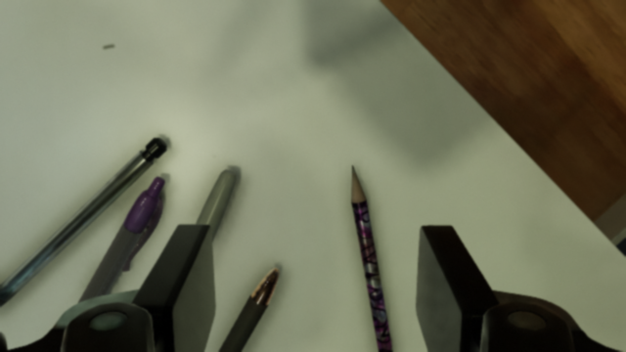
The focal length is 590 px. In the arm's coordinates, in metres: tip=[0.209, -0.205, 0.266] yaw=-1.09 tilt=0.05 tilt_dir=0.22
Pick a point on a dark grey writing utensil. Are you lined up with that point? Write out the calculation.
Dark grey writing utensil: at (258, 307)
Spot straight below the gripper: (309, 135)
Gap right in the image ≈ -0.027 m
Gap up in the image ≈ -0.088 m
Image right, in the arm's axes = (cos(yaw), sin(yaw)) = (cos(-1.09), sin(-1.09)) = (0.462, -0.887)
Image up, in the arm's axes = (-sin(yaw), cos(yaw)) = (0.887, 0.462)
Move = gap right * image right + gap up * image up = -0.027 * (0.462, -0.887) + (-0.088) * (0.887, 0.462) = (-0.091, -0.017) m
Goal = tip + move = (0.209, -0.205) + (-0.091, -0.017) = (0.118, -0.222) m
Distance to move = sqrt((-0.091)^2 + (-0.017)^2) = 0.093 m
Lined up (within 0.02 m)? 0.093 >= 0.02, so no
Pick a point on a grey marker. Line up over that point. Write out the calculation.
Grey marker: at (221, 198)
Spot straight below the gripper: (309, 135)
Gap right in the image ≈ -0.044 m
Gap up in the image ≈ -0.029 m
Image right, in the arm's axes = (cos(yaw), sin(yaw)) = (cos(-1.09), sin(-1.09)) = (0.462, -0.887)
Image up, in the arm's axes = (-sin(yaw), cos(yaw)) = (0.887, 0.462)
Move = gap right * image right + gap up * image up = -0.044 * (0.462, -0.887) + (-0.029) * (0.887, 0.462) = (-0.046, 0.026) m
Goal = tip + move = (0.209, -0.205) + (-0.046, 0.026) = (0.163, -0.179) m
Distance to move = sqrt((-0.046)^2 + 0.026^2) = 0.053 m
Already lined up (within 0.02 m)? 0.053 >= 0.02, so no
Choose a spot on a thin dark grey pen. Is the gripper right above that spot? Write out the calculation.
Thin dark grey pen: at (111, 194)
Spot straight below the gripper: (309, 135)
Gap right in the image ≈ -0.098 m
Gap up in the image ≈ -0.028 m
Image right, in the arm's axes = (cos(yaw), sin(yaw)) = (cos(-1.09), sin(-1.09)) = (0.462, -0.887)
Image up, in the arm's axes = (-sin(yaw), cos(yaw)) = (0.887, 0.462)
Move = gap right * image right + gap up * image up = -0.098 * (0.462, -0.887) + (-0.028) * (0.887, 0.462) = (-0.070, 0.074) m
Goal = tip + move = (0.209, -0.205) + (-0.070, 0.074) = (0.139, -0.131) m
Distance to move = sqrt((-0.070)^2 + 0.074^2) = 0.102 m
Lined up (within 0.02 m)? 0.102 >= 0.02, so no
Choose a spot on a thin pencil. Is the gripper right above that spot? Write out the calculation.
Thin pencil: at (374, 283)
Spot straight below the gripper: (309, 135)
Gap right in the image ≈ 0.033 m
Gap up in the image ≈ -0.076 m
Image right, in the arm's axes = (cos(yaw), sin(yaw)) = (cos(-1.09), sin(-1.09)) = (0.462, -0.887)
Image up, in the arm's axes = (-sin(yaw), cos(yaw)) = (0.887, 0.462)
Move = gap right * image right + gap up * image up = 0.033 * (0.462, -0.887) + (-0.076) * (0.887, 0.462) = (-0.052, -0.064) m
Goal = tip + move = (0.209, -0.205) + (-0.052, -0.064) = (0.157, -0.269) m
Distance to move = sqrt((-0.052)^2 + (-0.064)^2) = 0.082 m
Lined up (within 0.02 m)? 0.082 >= 0.02, so no
